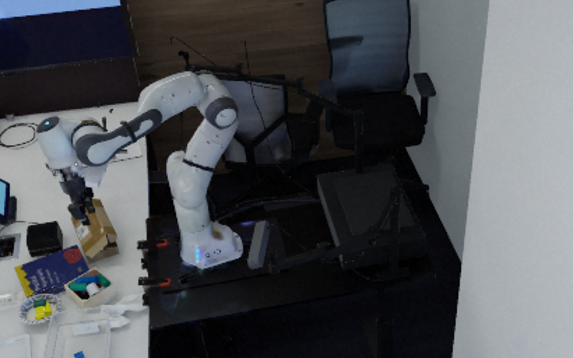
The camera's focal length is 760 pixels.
Looking through the camera, the clear plastic storage bin located at (99, 340) is about 279 centimeters away.
The range from the camera to the chair located at (396, 132) is 401 centimeters.
From where the picture was taken, pixel (130, 154) is about 370 centimeters away.
In this photo, of pixel (512, 274) and pixel (88, 271), the one closer to the camera is pixel (512, 274).
The extra depth of pixel (161, 60) over pixel (368, 348) is 69 centimeters.
